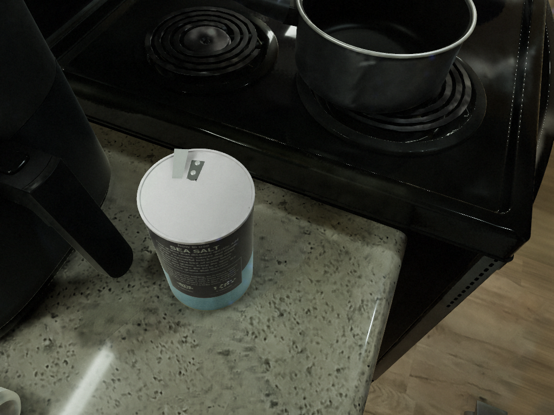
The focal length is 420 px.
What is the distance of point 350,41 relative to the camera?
54.1cm

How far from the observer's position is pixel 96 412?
0.352 m

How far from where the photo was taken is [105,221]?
1.142ft

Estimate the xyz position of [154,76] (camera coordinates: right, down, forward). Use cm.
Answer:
(-14.7, -15.7, 50.5)

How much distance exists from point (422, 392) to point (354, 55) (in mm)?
1086

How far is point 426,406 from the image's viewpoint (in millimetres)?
1172

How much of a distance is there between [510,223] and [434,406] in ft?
3.176

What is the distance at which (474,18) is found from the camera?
1.425 feet

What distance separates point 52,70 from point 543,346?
147.0cm

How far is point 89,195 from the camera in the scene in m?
0.329

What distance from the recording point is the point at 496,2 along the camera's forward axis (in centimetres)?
63.7

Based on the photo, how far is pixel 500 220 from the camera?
15.81 inches

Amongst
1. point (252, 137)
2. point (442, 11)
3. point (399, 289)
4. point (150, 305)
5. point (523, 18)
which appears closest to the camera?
point (150, 305)

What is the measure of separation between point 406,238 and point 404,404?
897 millimetres

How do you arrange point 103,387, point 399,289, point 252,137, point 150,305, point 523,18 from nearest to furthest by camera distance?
point 103,387 → point 150,305 → point 252,137 → point 399,289 → point 523,18

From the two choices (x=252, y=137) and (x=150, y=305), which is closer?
(x=150, y=305)

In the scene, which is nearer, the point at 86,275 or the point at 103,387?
the point at 103,387

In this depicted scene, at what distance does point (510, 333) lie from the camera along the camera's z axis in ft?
4.265

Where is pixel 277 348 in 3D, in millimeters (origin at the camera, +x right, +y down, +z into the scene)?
(1, 130, 388)

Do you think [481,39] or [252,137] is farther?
[481,39]

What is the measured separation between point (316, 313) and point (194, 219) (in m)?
0.173

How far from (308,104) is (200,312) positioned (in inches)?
10.22

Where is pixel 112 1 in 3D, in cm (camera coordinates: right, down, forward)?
(-22.5, -28.2, 57.6)
